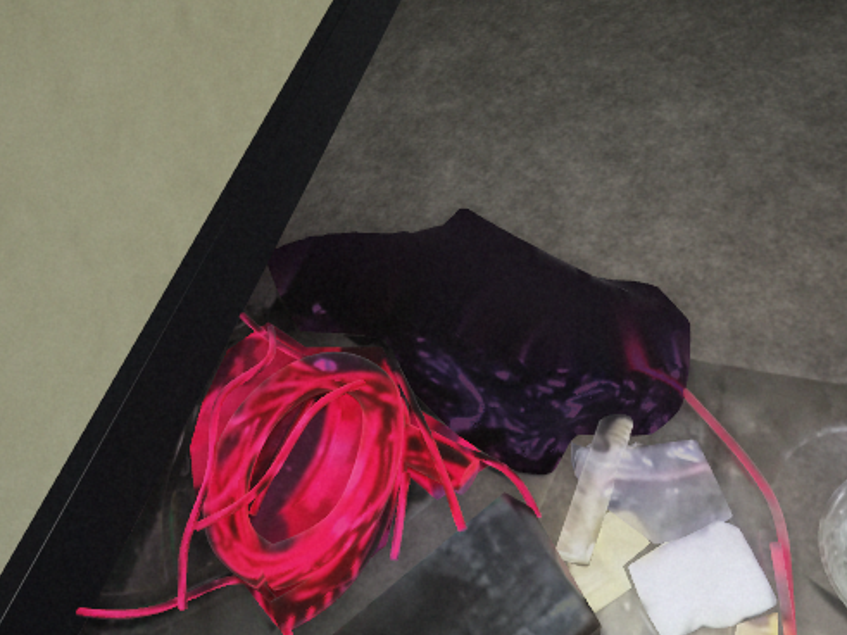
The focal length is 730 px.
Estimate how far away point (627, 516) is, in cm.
37.6
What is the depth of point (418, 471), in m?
0.405
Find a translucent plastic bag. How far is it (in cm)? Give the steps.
Pixel: (671, 492)
Edge pixels: (631, 445), (722, 627)
Span in the image = √((722 − 631)² + (627 − 445)²) = 203 px
True span ≈ 9.8 cm
Depth = focal length × true span / span in the image = 730 × 9.8 / 203 = 35.2 cm
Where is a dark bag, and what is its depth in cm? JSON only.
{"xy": [478, 356], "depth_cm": 41.0}
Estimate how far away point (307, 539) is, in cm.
37.7
